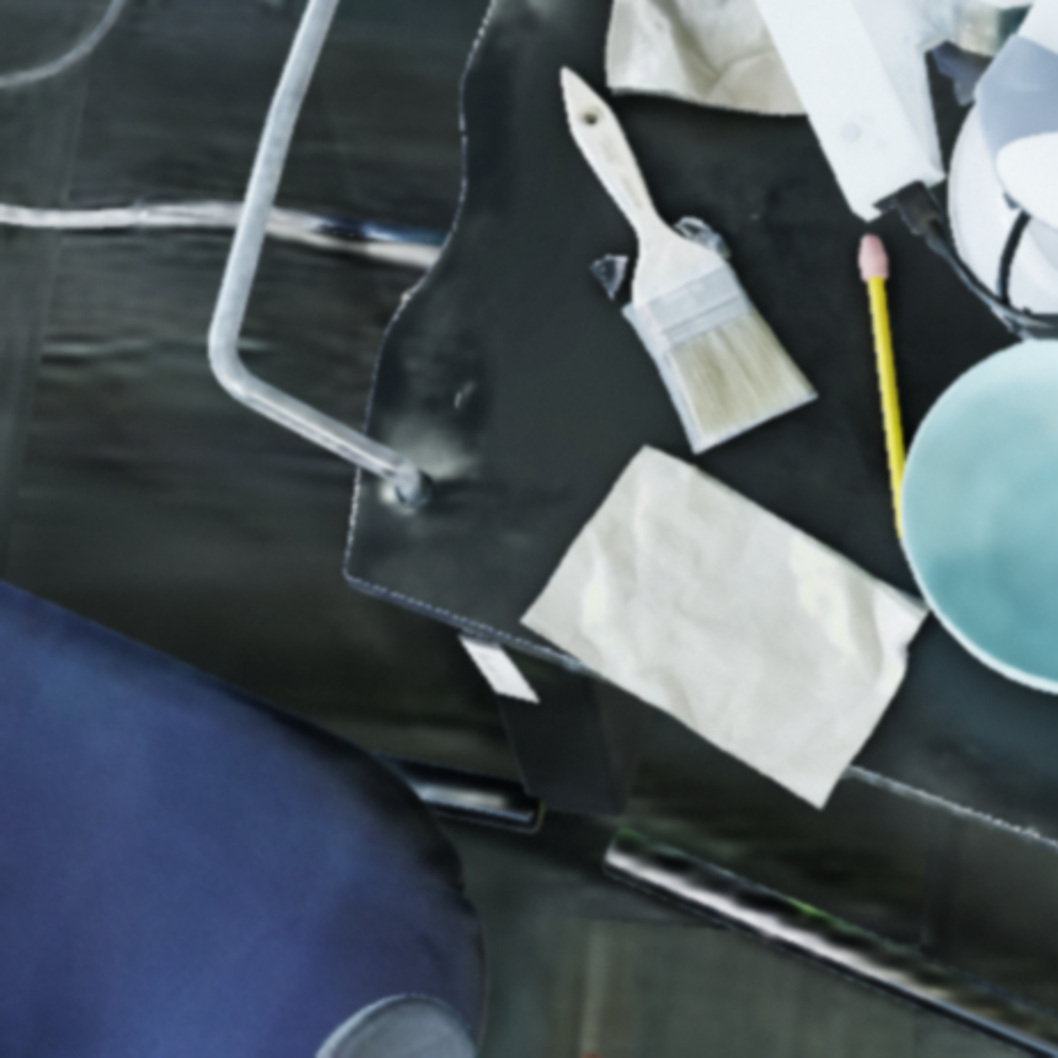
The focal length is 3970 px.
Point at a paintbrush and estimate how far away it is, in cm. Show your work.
Position in the image: (695, 308)
Edge pixels: (576, 75), (756, 425)
Apparent size = sqrt((756 - 576)**2 + (425 - 75)**2) = 394 px
Physical size ~ 19.9 cm
Distance = focal length * physical size / apparent size = 3970 * 19.9 / 394 = 200.5 cm
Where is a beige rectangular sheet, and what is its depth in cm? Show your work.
Position in the image: (786, 692)
Edge pixels: (583, 529), (883, 710)
Apparent size = sqrt((883 - 583)**2 + (710 - 529)**2) = 350 px
Physical size ~ 16.5 cm
Distance = focal length * physical size / apparent size = 3970 * 16.5 / 350 = 187.2 cm
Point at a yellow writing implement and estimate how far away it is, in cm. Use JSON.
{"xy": [873, 259], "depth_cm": 189.4}
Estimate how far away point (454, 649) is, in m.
2.556
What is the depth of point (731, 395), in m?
1.868
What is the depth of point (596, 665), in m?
1.824
